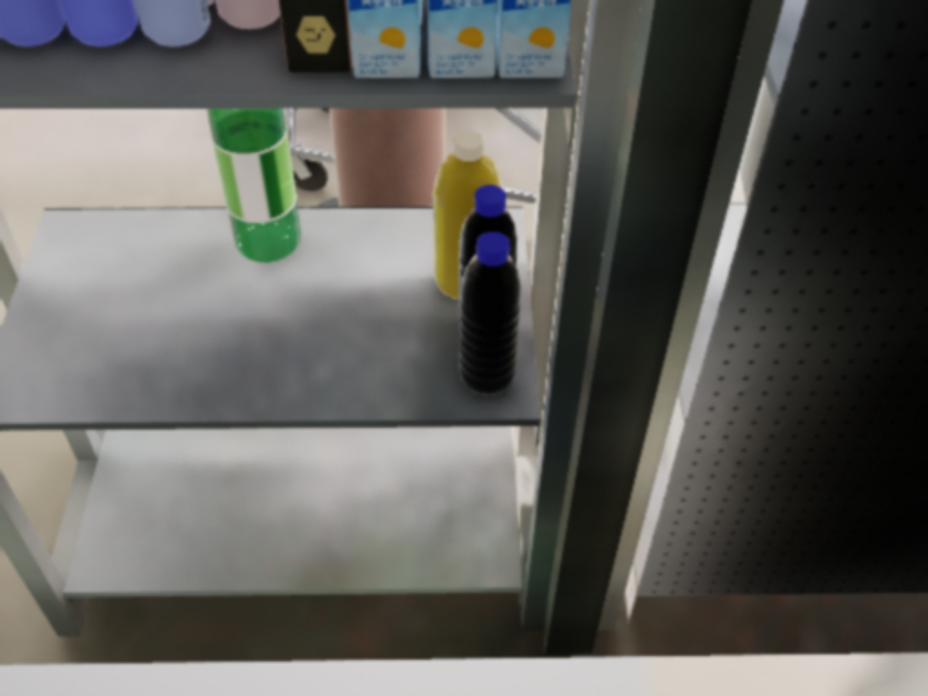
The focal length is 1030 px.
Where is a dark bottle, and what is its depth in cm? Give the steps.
Pixel: (495, 357)
Opposite edges: (460, 312), (519, 314)
Apparent size = sqrt((519 - 460)^2 + (314 - 312)^2) = 59 px
True size: about 5.9 cm
Depth = focal length * true size / apparent size = 1030 * 5.9 / 59 = 103.0 cm
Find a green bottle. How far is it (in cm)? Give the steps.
Pixel: (252, 173)
Opposite edges: (223, 188), (293, 177)
Apparent size = sqrt((293 - 223)^2 + (188 - 177)^2) = 71 px
True size: about 8.0 cm
Depth = focal length * true size / apparent size = 1030 * 8.0 / 71 = 116.1 cm
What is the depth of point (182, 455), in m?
1.511
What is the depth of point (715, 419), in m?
1.097
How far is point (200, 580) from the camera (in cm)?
137.9
